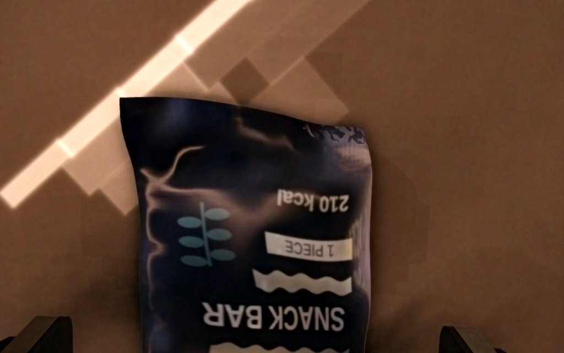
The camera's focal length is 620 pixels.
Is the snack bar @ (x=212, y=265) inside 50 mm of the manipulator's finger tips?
yes

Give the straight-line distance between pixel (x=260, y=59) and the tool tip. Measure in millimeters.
around 76 mm

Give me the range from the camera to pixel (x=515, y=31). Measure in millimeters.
around 170 mm

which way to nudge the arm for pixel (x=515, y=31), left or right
right

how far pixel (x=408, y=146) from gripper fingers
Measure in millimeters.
around 69 mm

